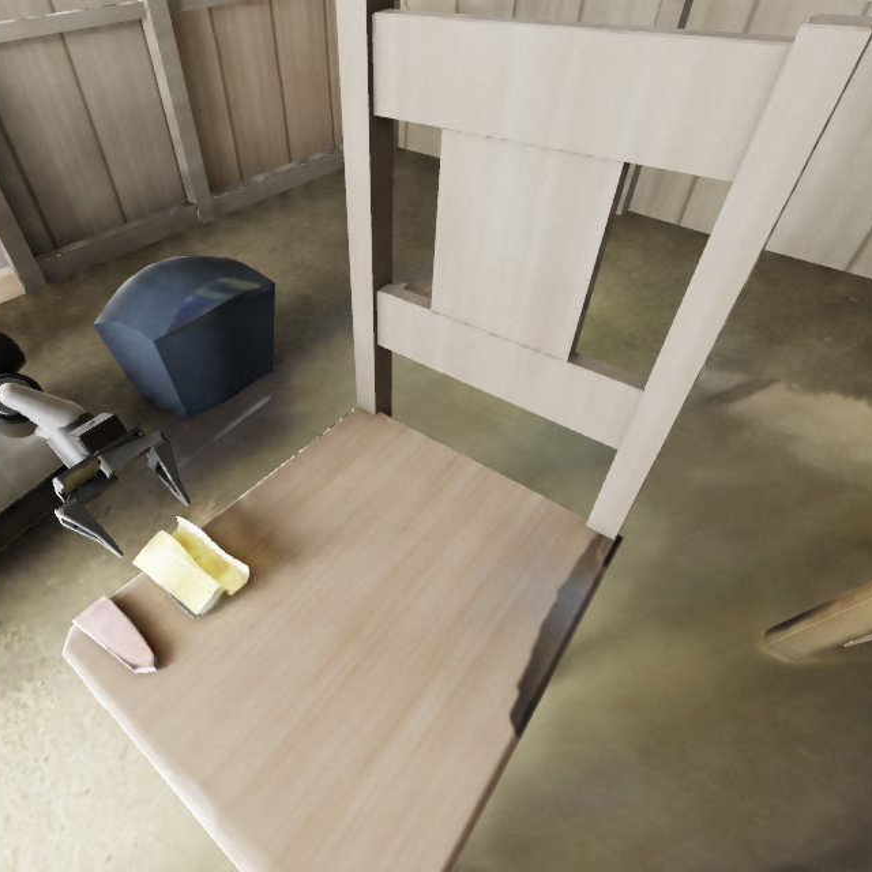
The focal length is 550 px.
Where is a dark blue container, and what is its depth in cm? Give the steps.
Position in the image: (177, 349)
Opposite edges: (125, 374), (268, 279)
Size in pixels = sqrt((268 - 125)^2 + (374 - 279)^2) = 172 px
True size: about 43.8 cm
Depth = focal length * true size / size in pixels = 550 * 43.8 / 172 = 140.1 cm
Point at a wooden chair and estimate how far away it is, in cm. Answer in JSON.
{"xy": [469, 624], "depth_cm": 53.9}
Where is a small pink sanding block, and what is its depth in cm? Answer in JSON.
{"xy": [113, 630], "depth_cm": 53.9}
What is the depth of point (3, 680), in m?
0.977
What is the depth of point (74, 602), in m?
1.079
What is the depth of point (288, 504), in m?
0.652
